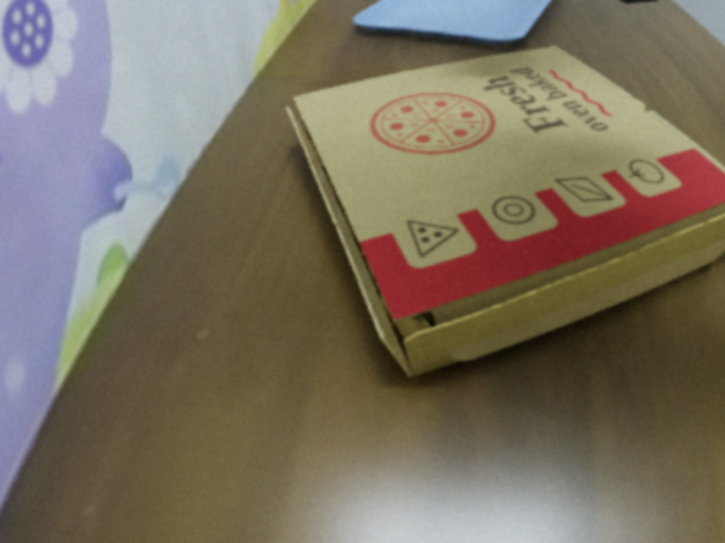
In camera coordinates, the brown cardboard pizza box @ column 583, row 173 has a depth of two hundred sixty-nine millimetres.
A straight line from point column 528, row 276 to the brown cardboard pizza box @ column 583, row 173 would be ninety-one millimetres long.
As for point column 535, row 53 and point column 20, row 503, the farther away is point column 535, row 53.
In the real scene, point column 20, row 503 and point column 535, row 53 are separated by four hundred ninety-one millimetres, point to point.
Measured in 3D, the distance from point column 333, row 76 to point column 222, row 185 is one hundred ninety-seven millimetres.
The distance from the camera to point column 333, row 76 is four hundred ninety-six millimetres.
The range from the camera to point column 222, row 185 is three hundred seventy-eight millimetres.
